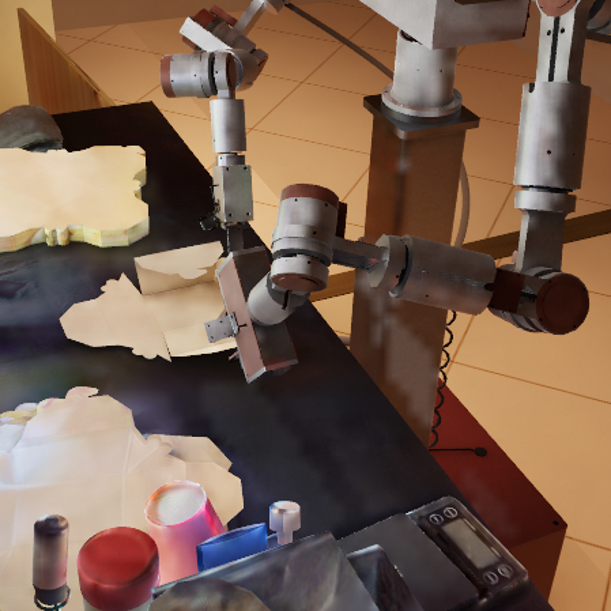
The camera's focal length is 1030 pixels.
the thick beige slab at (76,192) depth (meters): 1.75
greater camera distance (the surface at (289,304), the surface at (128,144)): surface at (128,144)
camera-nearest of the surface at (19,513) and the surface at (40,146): surface at (19,513)
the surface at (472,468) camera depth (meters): 2.24
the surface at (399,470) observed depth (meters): 1.28
